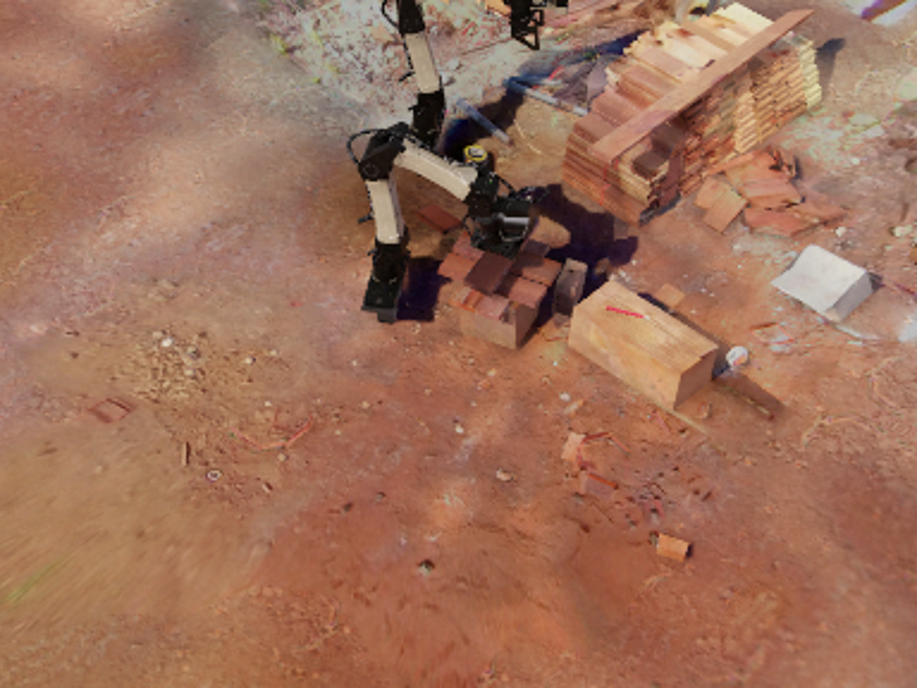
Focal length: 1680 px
The span of the pale timber block near (677, 371) from edge to edge is 19 centimetres.
The true length of the pale timber block near (677, 371), not its pixel size, is 34 centimetres.
From the viewpoint of this photo, the wood block near (574, 275) is 405 centimetres away.
Relative to the camera, the long plank near (657, 118) sits at a depth of 409 centimetres.
Measured across, the white block near (844, 280) comes to 20 centimetres.
